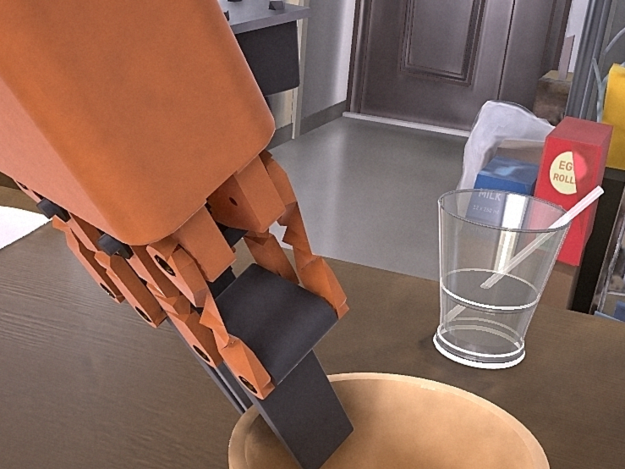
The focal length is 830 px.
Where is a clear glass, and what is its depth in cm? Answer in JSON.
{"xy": [475, 255], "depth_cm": 50.9}
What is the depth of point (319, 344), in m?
0.56
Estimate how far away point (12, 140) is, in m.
0.16
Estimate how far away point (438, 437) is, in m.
0.27
